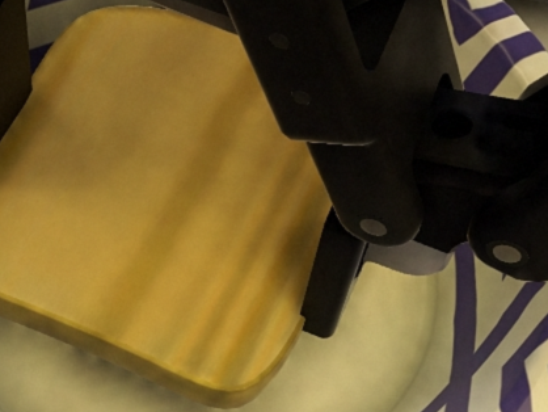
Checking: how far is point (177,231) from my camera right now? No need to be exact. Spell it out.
eight inches

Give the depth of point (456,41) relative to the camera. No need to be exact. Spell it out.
nine inches

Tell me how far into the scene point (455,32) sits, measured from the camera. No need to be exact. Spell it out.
nine inches

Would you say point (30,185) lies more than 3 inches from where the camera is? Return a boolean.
true

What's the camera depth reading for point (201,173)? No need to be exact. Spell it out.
eight inches

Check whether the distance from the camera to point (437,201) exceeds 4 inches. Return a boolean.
true

